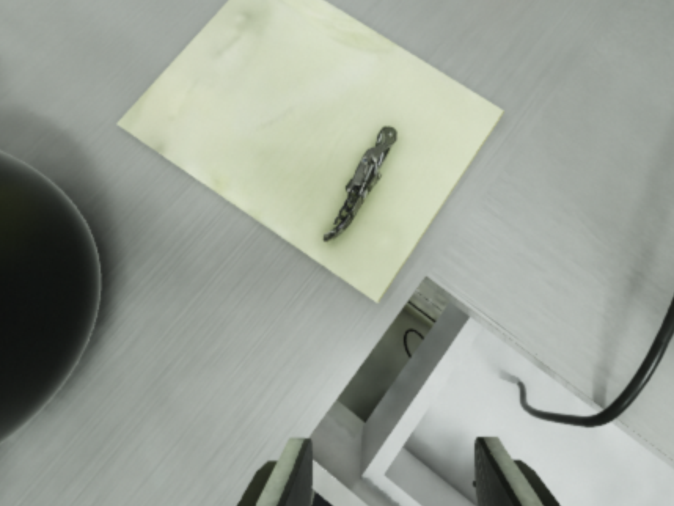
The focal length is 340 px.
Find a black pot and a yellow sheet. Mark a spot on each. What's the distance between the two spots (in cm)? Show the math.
Black pot: at (44, 344), depth ≈ 20.9 cm
Yellow sheet: at (271, 113), depth ≈ 30.3 cm
Offset in the image plane ≈ 21.0 cm
Depth offset = 30.3 − 20.9 = 9.4 cm
Total distance = √(offset in the image plane² + depth offset²) = √(21.0² + 9.4²) = 23.0 cm
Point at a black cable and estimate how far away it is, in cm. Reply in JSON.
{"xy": [633, 388], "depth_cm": 24.2}
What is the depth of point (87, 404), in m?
0.258
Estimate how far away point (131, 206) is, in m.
0.287
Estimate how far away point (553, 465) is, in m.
0.429
